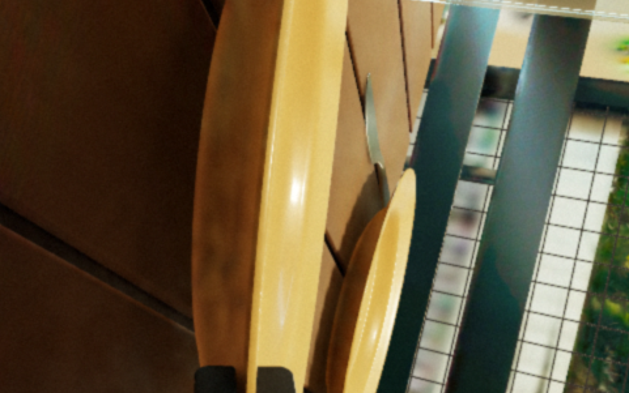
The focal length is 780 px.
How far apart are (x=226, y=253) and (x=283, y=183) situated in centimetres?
15.5

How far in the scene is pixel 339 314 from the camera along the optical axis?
0.527 meters

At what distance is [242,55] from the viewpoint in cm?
16.5

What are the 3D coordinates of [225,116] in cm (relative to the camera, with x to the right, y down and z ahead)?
(-1.9, -1.7, 16.5)

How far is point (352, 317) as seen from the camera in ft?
1.657

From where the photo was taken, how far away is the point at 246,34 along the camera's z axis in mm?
166

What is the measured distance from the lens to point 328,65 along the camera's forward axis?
324 millimetres

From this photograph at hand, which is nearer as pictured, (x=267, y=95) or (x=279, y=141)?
(x=267, y=95)

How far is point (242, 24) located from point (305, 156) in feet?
0.512

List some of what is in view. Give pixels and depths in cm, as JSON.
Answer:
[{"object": "silver knife", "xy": [377, 156], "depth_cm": 56.2}, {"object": "yellow plate", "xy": [366, 303], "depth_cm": 65.4}]

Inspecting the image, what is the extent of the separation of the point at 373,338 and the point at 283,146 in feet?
1.273

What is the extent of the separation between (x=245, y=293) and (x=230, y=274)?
0.027 m

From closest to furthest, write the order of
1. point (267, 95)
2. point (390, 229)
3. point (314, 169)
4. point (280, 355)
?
1. point (267, 95)
2. point (280, 355)
3. point (314, 169)
4. point (390, 229)

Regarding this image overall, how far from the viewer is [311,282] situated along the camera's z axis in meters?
0.337

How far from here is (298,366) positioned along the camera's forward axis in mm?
313

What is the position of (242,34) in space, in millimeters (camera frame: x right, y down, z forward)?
(-15, -34, 168)

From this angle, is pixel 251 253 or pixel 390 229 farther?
pixel 390 229

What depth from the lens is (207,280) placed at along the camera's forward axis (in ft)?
0.559
